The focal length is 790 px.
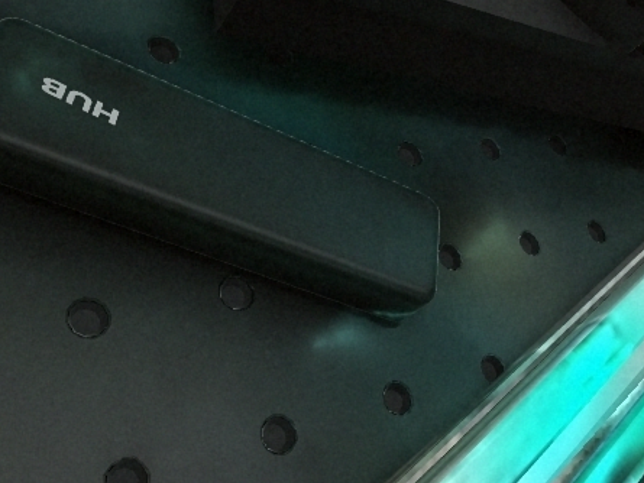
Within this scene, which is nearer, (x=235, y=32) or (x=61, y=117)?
(x=61, y=117)

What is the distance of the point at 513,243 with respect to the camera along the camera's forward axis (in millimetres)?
179

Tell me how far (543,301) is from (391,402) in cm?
4.8

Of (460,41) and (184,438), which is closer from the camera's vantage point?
(184,438)

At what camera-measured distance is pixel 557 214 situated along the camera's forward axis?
19.1cm

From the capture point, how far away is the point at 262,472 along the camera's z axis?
0.13 metres

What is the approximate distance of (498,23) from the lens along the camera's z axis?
152mm

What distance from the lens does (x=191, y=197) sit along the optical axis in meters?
0.13

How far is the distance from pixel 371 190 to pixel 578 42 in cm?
5.7

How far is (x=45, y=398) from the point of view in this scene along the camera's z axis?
0.12 m

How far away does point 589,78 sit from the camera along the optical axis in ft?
0.60

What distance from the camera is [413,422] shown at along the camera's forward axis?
14.6cm

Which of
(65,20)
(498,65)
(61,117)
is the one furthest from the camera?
(498,65)

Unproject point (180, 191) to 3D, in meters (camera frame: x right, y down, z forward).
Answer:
(-0.022, -0.008, 0.128)

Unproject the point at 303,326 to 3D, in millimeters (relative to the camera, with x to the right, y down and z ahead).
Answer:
(-3, 15, 144)

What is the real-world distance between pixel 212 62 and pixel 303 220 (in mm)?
43

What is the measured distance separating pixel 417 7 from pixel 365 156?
0.04 metres
